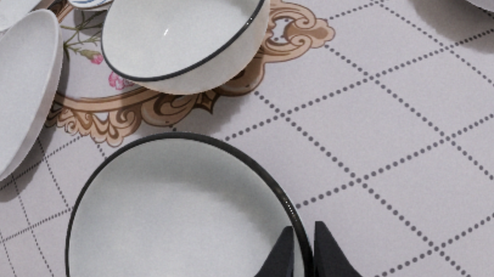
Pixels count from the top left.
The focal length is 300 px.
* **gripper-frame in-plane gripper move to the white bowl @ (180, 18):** left by 0.097 m, up by 0.066 m
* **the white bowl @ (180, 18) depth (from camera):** 0.220 m
